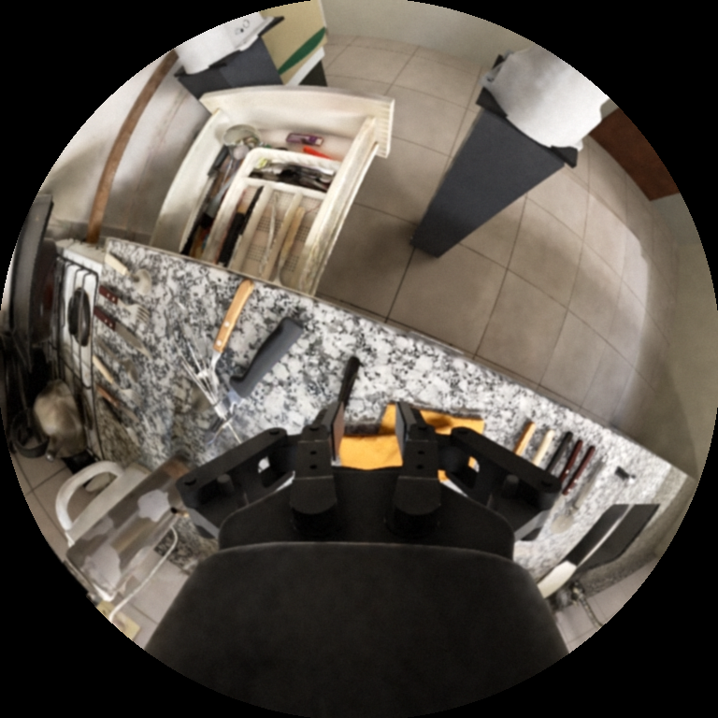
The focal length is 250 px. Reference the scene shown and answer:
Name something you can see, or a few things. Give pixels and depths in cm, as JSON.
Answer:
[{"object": "cream handled spoon", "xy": [145, 278], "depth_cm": 25.1}, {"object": "black handled knife", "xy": [239, 384], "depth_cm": 25.2}, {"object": "cream cutlery organizer tray", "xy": [246, 257], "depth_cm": 39.1}, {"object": "utensil", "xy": [288, 241], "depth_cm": 37.2}, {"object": "open white drawer", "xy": [292, 110], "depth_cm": 27.6}, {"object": "steel whisk", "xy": [219, 406], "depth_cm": 25.3}]

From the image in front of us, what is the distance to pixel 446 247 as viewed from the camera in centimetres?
80.0

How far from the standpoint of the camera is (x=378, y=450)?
0.26 meters

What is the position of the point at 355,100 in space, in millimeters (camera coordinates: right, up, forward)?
(-5, 389, 231)

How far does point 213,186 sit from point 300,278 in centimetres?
32.7

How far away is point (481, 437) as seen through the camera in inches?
3.77

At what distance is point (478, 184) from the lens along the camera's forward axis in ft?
1.21

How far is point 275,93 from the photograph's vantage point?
227 millimetres

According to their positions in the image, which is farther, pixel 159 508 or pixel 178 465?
pixel 178 465

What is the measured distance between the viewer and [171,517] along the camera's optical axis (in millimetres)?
217

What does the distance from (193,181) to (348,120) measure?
32.2 cm

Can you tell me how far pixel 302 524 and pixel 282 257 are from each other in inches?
15.88

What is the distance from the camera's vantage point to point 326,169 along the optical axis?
0.34 metres

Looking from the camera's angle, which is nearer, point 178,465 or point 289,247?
point 178,465

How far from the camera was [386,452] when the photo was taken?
0.26 m

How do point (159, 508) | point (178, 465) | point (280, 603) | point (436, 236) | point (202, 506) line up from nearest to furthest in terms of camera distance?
1. point (280, 603)
2. point (202, 506)
3. point (159, 508)
4. point (178, 465)
5. point (436, 236)

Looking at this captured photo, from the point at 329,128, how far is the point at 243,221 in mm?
241

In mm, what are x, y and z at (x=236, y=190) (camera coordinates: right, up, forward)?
(-222, 305, 341)
